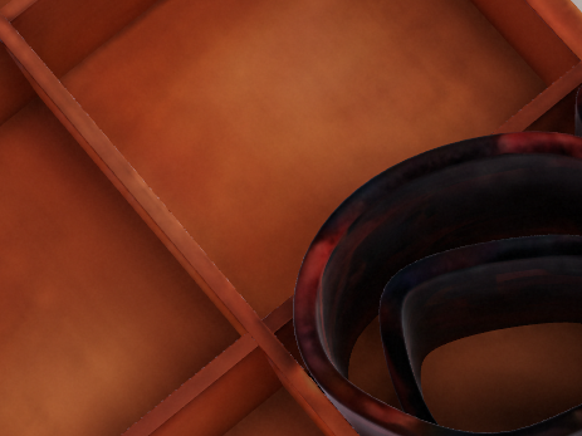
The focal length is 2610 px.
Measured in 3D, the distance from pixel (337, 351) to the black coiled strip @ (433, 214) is 0.04 meters.
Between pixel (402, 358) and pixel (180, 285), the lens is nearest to pixel (402, 358).
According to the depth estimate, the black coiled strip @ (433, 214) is 0.51 meters from the camera.
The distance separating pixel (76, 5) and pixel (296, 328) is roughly 0.10 meters.
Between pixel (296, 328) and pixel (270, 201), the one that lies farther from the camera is pixel (270, 201).
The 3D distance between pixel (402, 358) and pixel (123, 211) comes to 0.10 meters.
